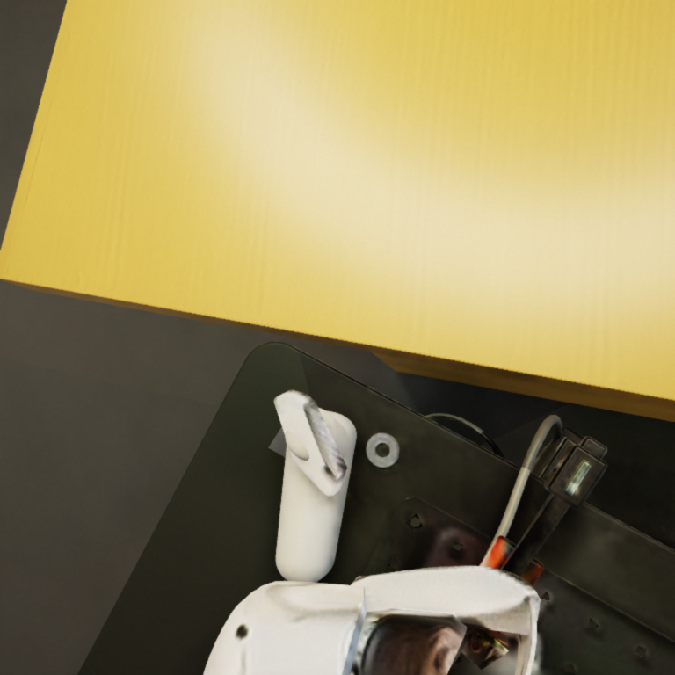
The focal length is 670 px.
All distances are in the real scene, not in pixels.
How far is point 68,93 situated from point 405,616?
41.1 centimetres

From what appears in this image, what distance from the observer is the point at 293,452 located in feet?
1.128

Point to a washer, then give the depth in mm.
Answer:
[387,460], 386 mm

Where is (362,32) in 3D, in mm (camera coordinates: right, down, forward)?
(16, -197, 435)

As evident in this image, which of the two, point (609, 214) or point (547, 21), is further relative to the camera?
point (547, 21)

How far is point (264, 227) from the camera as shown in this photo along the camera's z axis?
430 millimetres

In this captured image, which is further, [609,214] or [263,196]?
[263,196]

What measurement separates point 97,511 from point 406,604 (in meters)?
1.333

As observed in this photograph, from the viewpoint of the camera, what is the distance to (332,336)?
0.409 meters

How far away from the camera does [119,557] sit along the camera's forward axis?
4.779 ft

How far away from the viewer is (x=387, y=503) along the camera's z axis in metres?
0.385

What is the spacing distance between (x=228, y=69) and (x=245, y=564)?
31.8cm

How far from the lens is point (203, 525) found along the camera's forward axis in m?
0.406

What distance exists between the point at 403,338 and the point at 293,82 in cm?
18.5

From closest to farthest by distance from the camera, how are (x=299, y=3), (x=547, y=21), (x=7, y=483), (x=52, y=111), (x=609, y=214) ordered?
1. (x=609, y=214)
2. (x=547, y=21)
3. (x=299, y=3)
4. (x=52, y=111)
5. (x=7, y=483)

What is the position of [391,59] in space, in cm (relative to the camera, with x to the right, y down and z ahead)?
(3.4, -17.7, 42.8)

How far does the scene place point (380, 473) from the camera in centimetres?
38.8

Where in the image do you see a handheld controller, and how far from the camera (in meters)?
[311, 527], 0.361 meters

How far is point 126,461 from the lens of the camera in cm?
148.6
